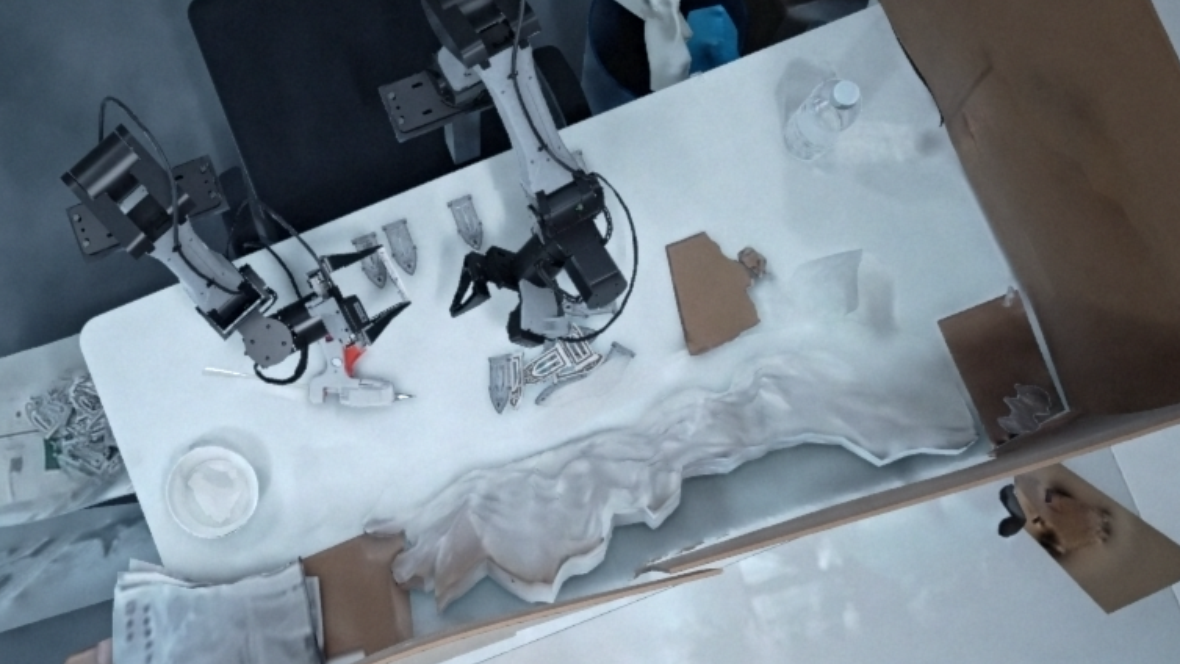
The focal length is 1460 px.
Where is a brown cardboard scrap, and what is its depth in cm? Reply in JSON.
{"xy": [703, 277], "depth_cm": 197.1}
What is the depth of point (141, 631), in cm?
192.2
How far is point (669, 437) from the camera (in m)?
1.90
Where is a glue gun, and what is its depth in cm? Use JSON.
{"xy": [365, 395], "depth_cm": 194.8}
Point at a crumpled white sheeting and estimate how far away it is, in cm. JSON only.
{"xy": [795, 371], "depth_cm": 193.1}
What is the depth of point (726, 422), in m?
1.89
